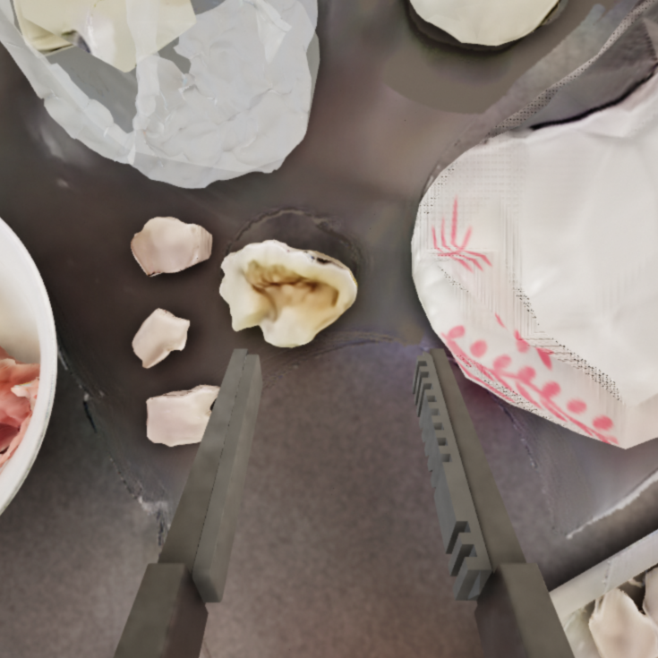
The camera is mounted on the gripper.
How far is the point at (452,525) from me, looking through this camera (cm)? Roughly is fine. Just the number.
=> 8
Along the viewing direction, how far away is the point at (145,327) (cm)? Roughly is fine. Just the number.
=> 21
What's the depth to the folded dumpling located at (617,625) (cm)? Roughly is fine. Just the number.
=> 18
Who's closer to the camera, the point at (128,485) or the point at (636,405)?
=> point at (636,405)
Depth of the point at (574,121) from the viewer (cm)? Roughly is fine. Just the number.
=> 14
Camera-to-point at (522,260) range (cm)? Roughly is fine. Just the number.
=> 12
